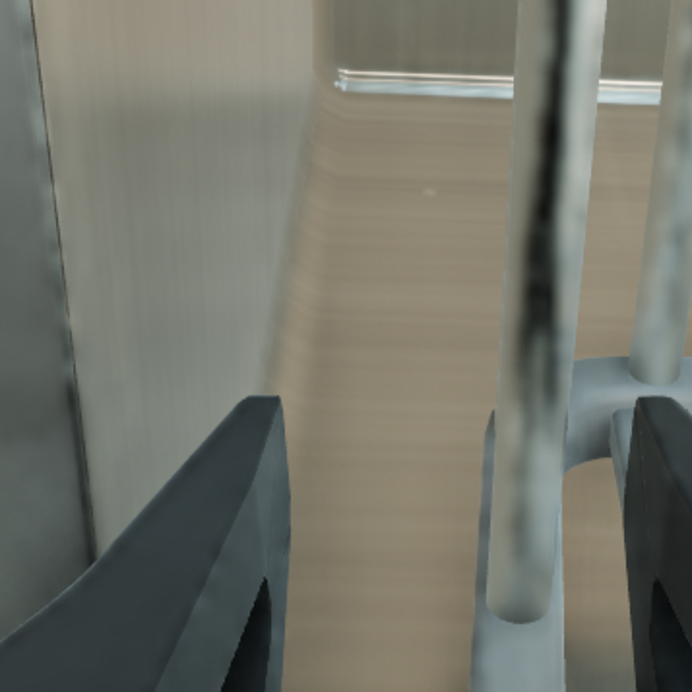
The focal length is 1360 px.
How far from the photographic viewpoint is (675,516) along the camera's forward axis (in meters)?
0.091

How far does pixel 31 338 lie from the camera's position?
8.8cm

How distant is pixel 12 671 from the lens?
7.0 centimetres

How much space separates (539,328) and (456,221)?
146mm

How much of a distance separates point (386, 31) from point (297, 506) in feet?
0.462

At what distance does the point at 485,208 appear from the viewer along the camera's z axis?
260mm

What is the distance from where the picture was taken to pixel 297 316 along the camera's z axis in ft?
0.739

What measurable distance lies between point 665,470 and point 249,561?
2.9 cm

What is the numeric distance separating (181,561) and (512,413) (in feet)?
0.142

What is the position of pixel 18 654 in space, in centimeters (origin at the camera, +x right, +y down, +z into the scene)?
(-1.7, 1.6, 7.2)

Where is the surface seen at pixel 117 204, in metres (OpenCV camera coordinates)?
(-0.017, -0.010, 0.101)

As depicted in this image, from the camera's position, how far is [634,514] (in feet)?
0.359

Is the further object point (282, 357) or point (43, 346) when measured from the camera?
point (282, 357)

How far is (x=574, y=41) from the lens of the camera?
9.6 centimetres

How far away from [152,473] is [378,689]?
0.181 ft

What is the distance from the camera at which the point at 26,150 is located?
81 mm

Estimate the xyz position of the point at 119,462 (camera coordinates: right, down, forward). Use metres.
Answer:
(-0.017, 0.009, 0.106)

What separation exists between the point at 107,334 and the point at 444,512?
96mm

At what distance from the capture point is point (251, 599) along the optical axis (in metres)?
0.094
